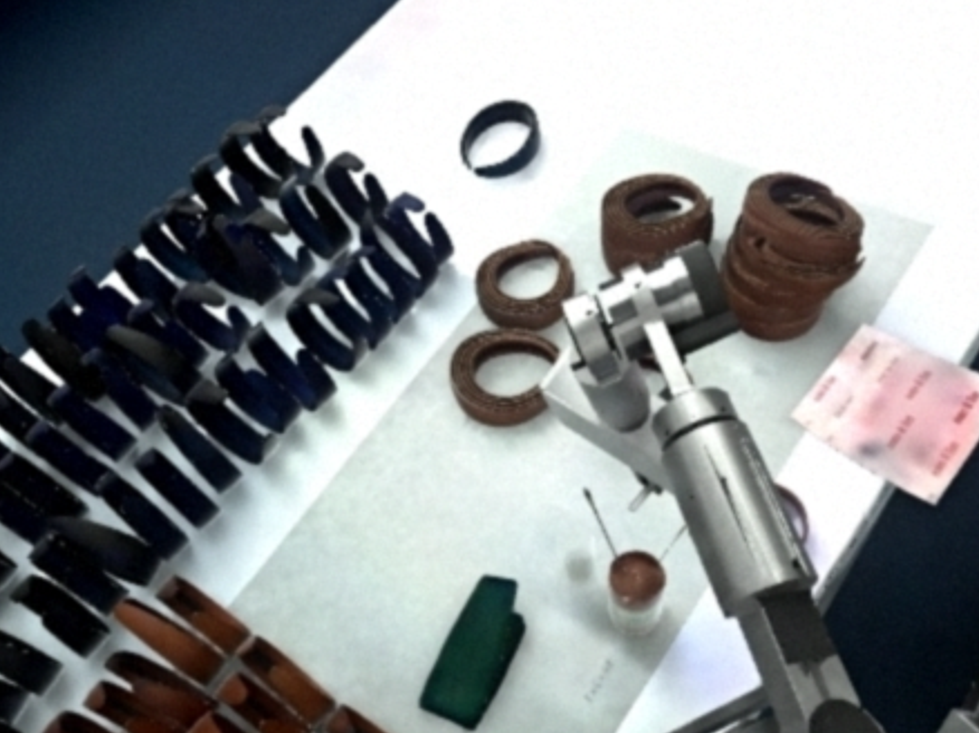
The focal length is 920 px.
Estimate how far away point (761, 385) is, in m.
1.247
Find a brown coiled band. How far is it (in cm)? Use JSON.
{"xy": [508, 320], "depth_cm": 130.9}
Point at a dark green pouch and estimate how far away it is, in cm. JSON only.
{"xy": [454, 689], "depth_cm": 109.1}
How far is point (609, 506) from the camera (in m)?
1.192
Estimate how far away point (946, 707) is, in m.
1.749
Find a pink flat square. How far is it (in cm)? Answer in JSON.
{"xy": [854, 412], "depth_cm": 120.9}
